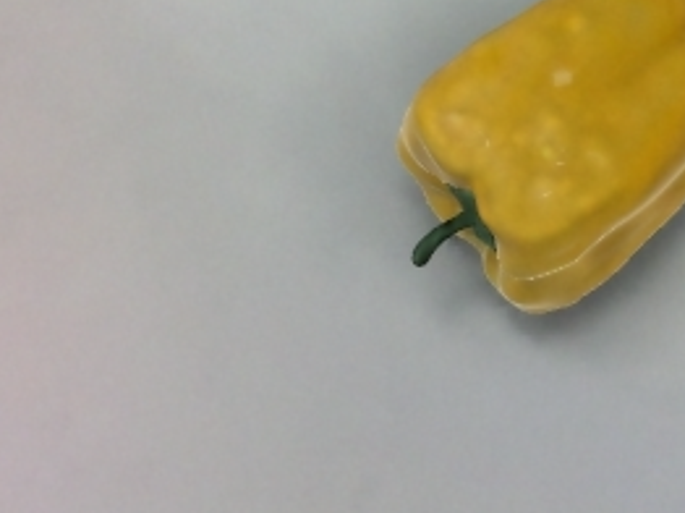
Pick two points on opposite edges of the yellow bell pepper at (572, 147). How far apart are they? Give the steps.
Physical size ≈ 7.3 cm
Edges: (486, 34), (645, 242)
Size in the image = √((645 - 486)² + (242 - 34)²) = 262 px
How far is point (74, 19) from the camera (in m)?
0.692
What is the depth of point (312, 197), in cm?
67.0
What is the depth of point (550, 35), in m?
0.606
